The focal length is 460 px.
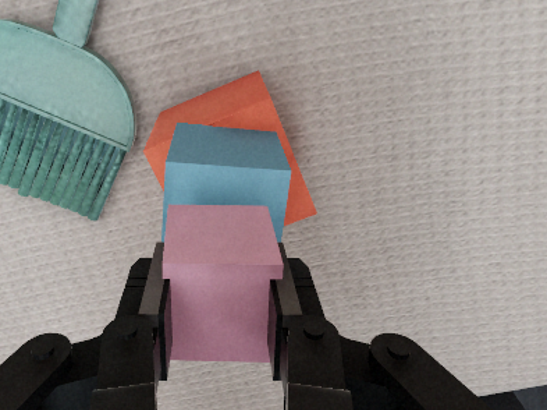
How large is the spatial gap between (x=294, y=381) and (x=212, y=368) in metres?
0.30

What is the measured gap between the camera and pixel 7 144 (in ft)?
0.92

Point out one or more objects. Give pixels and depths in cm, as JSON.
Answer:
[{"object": "green hand brush", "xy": [74, 128], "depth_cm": 27.6}, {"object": "pink cube", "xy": [224, 253], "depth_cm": 13.8}]

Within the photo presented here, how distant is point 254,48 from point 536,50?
0.17m

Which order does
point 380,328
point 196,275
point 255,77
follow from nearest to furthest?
1. point 196,275
2. point 255,77
3. point 380,328

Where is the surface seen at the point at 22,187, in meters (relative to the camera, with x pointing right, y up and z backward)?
(-0.167, 0.011, -0.292)

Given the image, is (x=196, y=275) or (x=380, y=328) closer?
(x=196, y=275)

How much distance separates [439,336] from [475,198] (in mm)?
118

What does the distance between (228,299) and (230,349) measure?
1.8 centimetres

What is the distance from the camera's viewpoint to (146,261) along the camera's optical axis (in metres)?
0.15

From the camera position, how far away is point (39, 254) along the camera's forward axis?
0.33 metres

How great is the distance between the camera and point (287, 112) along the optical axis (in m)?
0.30

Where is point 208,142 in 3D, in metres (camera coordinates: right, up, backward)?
(-0.030, 0.028, -0.203)

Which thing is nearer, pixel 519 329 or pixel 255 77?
pixel 255 77

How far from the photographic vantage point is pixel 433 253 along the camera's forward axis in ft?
1.18

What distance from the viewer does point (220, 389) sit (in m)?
0.40

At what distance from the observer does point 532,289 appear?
0.38 meters

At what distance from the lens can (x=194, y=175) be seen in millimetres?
183
